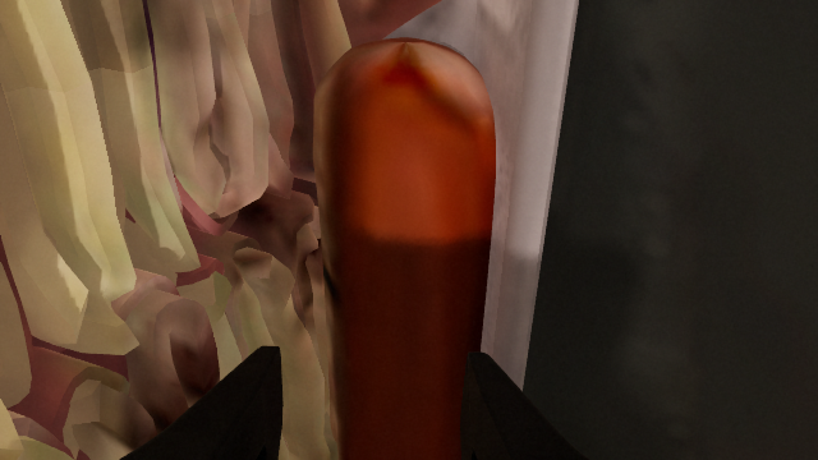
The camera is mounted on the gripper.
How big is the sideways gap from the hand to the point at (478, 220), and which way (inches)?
Looks like 0.6 in right.

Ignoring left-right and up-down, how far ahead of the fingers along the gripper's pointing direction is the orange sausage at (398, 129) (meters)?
Roughly 0.010 m.

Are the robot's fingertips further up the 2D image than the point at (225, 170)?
No.

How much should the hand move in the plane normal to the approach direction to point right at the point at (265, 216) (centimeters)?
Go 1.8 cm left and 1.8 cm up.

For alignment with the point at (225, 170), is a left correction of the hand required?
yes

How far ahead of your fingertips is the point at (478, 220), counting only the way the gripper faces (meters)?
The point at (478, 220): 0.009 m.

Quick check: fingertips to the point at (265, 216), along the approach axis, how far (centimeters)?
The point at (265, 216) is 1.9 cm ahead.

